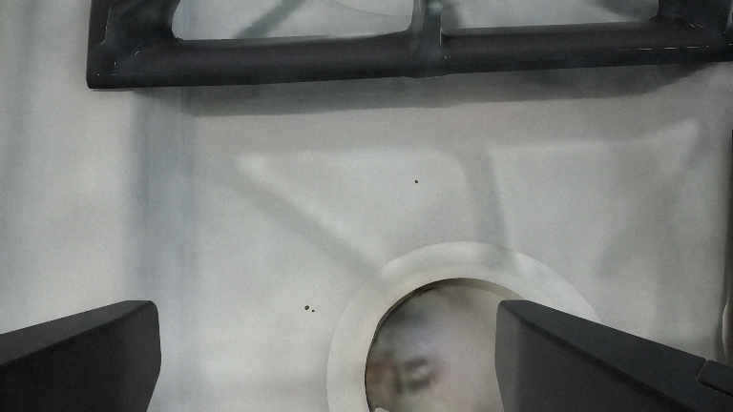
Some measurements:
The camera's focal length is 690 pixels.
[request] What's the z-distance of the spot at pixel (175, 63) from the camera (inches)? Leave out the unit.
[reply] 10.3
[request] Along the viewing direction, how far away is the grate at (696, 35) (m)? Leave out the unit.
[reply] 0.278
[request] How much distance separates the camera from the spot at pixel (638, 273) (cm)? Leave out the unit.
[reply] 27.1
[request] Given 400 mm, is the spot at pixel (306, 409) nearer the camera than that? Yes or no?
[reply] Yes.
